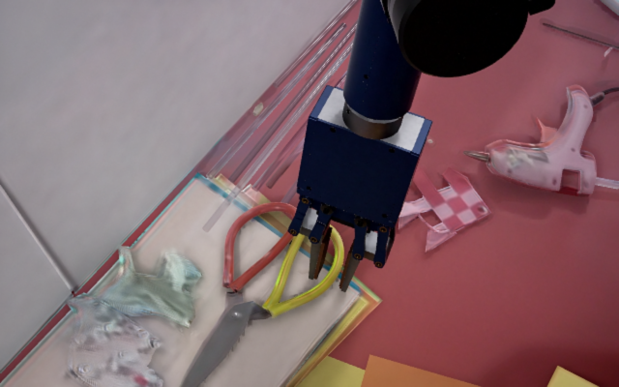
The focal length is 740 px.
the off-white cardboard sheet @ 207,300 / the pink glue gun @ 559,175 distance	35.3 centimetres
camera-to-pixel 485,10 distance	34.2 centimetres
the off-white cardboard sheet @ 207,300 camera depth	66.5 centimetres
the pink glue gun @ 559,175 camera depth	70.6 centimetres
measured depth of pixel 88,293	67.0 centimetres
